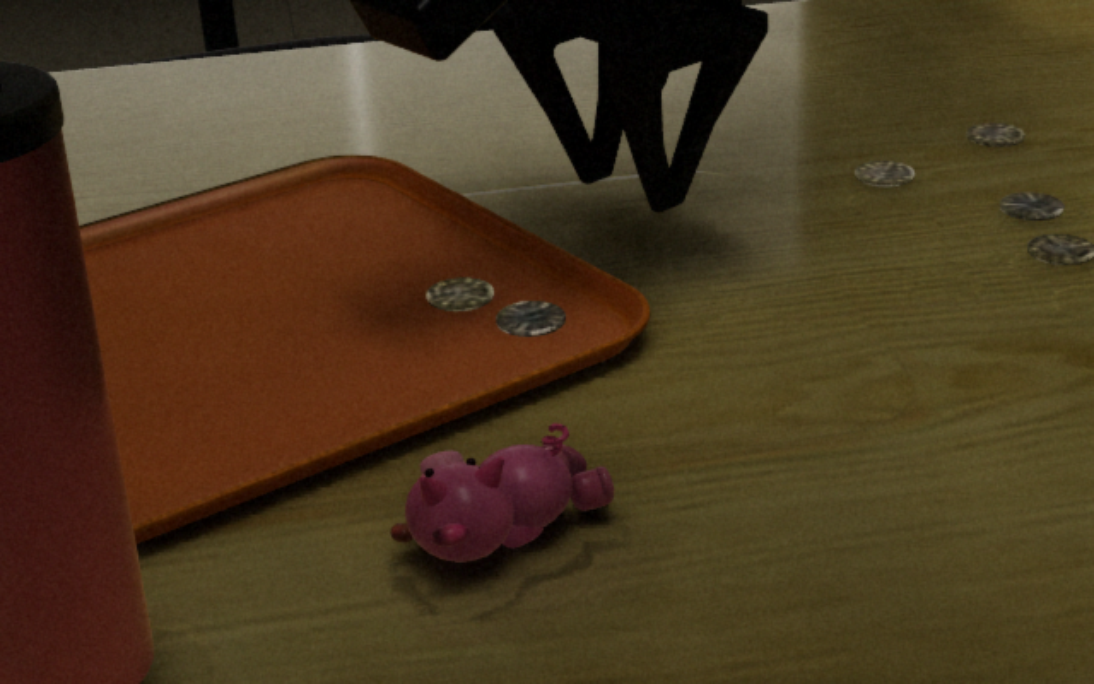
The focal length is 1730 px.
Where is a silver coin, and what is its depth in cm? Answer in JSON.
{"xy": [894, 171], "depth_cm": 73.6}
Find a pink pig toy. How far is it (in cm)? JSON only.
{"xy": [546, 474], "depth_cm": 49.9}
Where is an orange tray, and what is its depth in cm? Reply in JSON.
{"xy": [199, 325], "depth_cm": 63.3}
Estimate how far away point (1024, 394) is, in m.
0.571
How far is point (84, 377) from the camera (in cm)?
41.2
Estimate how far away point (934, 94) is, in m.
0.823
